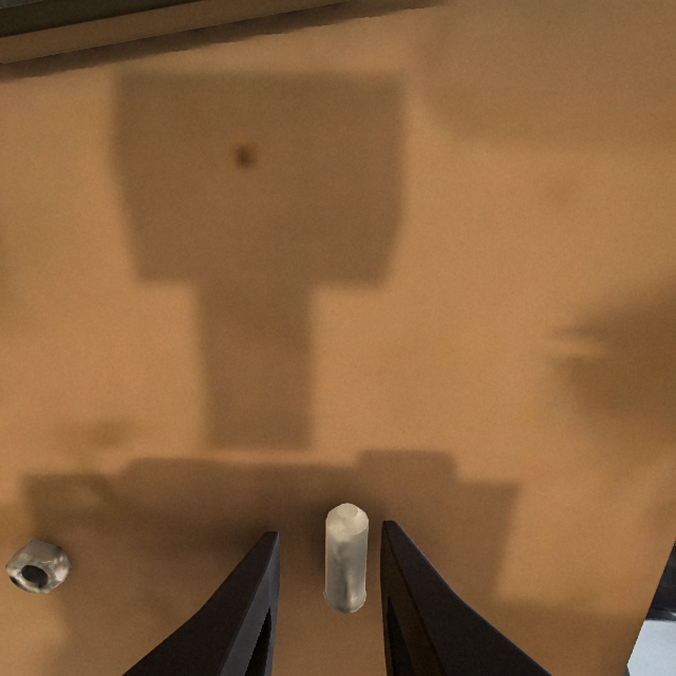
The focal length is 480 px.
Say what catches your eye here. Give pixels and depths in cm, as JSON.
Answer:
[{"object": "nut", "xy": [36, 570], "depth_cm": 11.6}, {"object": "small silver cylinder", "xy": [349, 551], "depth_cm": 10.2}]

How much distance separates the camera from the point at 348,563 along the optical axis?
103mm

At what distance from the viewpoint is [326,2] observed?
6.9cm

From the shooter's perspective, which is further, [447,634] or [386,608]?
[386,608]

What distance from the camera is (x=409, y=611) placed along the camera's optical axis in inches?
2.85

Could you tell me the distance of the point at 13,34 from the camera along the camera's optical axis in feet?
0.20

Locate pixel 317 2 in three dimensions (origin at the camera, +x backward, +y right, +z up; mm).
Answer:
(-68, -3, 47)

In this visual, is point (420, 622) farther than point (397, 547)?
No

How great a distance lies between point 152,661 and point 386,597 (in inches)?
1.97

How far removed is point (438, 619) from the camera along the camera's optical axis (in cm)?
6.5

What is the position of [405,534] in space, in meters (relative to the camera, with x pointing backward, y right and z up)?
(-0.096, 0.013, -0.039)

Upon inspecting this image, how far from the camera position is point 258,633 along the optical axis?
0.267 feet

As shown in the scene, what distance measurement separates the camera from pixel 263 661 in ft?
0.29

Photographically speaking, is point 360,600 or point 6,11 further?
point 360,600

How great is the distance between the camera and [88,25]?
0.06 m
